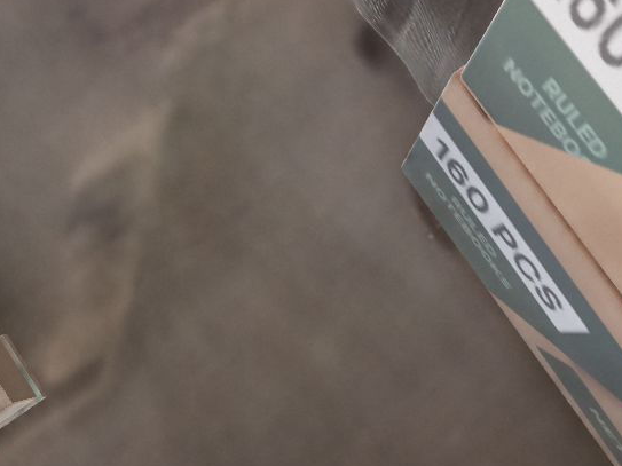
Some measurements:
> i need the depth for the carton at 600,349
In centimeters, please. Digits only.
62.6
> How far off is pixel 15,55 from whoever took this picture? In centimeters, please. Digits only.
102.3
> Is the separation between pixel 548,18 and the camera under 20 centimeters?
No.
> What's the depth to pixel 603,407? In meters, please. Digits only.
0.722
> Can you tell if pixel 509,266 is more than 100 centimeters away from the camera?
No.
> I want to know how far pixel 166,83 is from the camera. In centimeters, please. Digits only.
101.9
